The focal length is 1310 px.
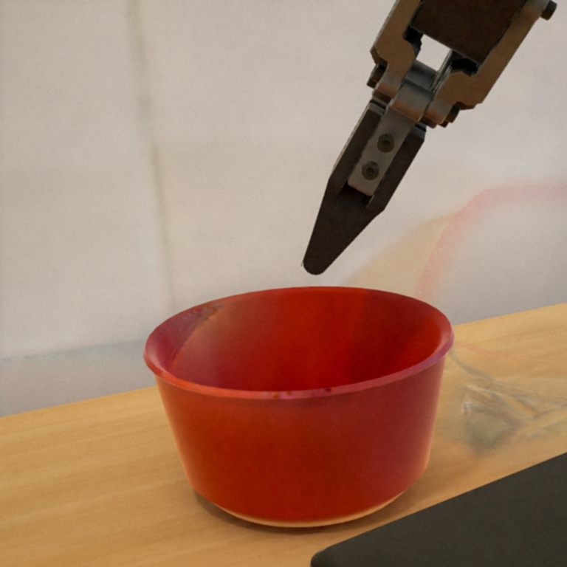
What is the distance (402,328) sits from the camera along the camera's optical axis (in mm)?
465

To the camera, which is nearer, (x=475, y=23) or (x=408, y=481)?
(x=475, y=23)

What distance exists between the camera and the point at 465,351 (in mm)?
563

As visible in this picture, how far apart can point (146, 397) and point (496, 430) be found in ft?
0.480

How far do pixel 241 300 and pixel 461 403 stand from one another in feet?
0.324

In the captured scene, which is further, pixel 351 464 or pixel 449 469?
pixel 449 469

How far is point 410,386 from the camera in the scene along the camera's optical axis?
15.90 inches

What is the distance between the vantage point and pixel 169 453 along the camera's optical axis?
483 millimetres

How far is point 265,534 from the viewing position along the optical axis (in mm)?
418

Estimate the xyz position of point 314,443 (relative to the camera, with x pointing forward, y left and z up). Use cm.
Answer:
(39.8, -1.0, -4.9)

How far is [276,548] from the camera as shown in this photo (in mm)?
410

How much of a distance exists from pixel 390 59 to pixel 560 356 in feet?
0.688

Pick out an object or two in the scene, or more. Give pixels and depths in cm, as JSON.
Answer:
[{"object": "red bowl", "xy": [314, 382], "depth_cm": 48.6}]

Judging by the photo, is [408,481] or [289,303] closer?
[408,481]

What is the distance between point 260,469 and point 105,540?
0.195ft

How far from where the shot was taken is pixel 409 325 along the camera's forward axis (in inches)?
18.20

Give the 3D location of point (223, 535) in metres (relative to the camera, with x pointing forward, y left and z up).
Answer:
(0.420, 0.019, -0.081)

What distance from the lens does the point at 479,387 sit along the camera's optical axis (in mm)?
523
